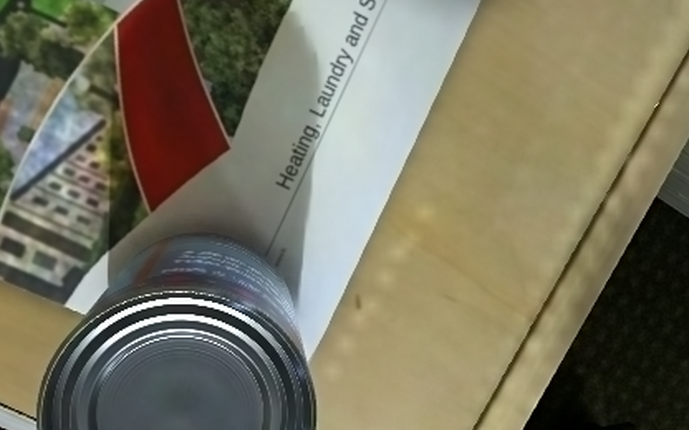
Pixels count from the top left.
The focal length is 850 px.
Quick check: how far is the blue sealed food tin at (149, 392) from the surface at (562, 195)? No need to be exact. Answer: ~20 cm.
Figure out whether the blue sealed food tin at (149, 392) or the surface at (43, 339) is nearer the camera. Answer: The blue sealed food tin at (149, 392).
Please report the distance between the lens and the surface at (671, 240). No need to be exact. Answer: ~110 cm.
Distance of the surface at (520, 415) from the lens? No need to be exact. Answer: ~36 cm.
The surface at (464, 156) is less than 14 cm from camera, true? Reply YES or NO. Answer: NO.
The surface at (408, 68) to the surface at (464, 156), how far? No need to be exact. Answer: ~4 cm.
